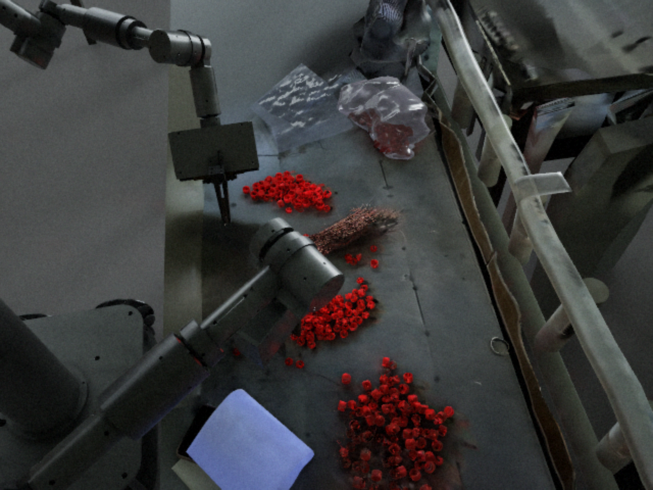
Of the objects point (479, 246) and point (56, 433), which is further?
point (56, 433)

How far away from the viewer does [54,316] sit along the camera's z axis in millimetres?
1510

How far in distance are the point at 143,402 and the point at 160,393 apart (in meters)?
0.017

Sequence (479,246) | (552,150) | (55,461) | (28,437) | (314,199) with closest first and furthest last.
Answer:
(55,461) → (479,246) → (314,199) → (28,437) → (552,150)

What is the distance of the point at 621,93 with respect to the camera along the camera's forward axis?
1.608 m

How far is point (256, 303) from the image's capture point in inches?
22.93

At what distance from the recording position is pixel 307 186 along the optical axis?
1159 millimetres

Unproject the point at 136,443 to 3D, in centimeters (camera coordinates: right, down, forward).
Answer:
(-43.6, 45.5, 130.2)

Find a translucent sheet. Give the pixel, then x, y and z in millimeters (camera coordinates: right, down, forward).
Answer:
[305, 108], at (-48, -313, 1306)

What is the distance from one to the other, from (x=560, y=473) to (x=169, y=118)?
1.054 meters

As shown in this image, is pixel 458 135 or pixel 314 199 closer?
pixel 314 199

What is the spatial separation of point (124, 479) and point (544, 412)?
914mm

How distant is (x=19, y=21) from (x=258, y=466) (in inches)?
36.15

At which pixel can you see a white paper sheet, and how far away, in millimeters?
[252,446], 806 millimeters

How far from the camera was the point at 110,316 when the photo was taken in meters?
1.504

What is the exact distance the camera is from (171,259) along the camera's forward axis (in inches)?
41.93

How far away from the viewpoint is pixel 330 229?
3.486 ft

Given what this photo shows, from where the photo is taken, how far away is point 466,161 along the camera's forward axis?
1267 mm

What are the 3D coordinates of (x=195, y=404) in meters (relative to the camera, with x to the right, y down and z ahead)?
(-0.207, 0.252, 0.896)
